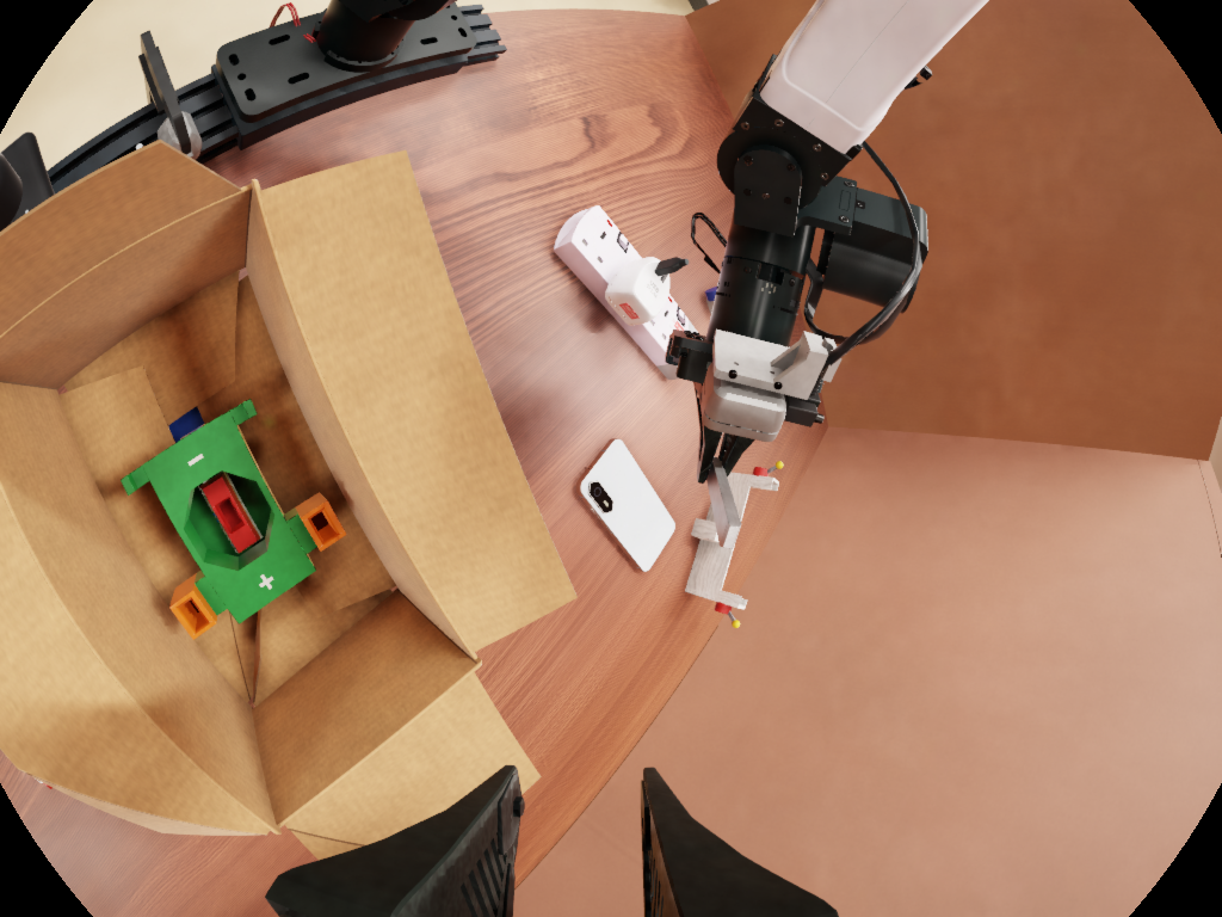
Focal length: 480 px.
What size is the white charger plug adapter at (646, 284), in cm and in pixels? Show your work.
True size ≈ 5.1 cm
Edge pixels: (619, 269), (667, 297)
Size in the image = √((667 − 619)² + (297 − 269)²) = 56 px
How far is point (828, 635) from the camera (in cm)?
55.3
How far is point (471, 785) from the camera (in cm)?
17.3
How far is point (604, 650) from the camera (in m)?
0.493
